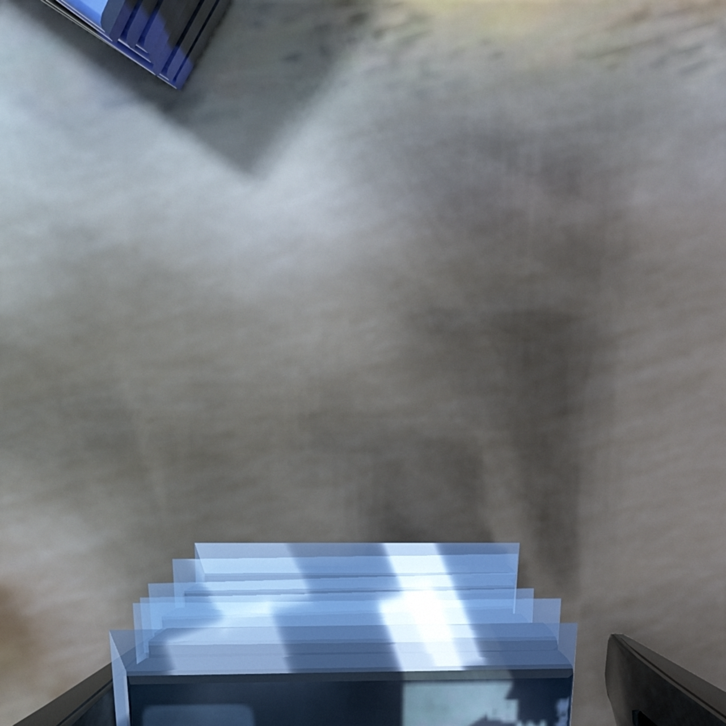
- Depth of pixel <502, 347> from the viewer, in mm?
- Depth: 86 mm.
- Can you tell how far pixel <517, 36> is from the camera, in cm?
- Approximately 7.9 cm.
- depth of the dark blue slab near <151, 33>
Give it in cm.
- It's about 6.4 cm away.
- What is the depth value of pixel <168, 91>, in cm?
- It's 7.7 cm away.
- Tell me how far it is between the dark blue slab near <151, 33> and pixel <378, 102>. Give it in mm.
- roughly 43 mm
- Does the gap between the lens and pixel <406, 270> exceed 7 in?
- No
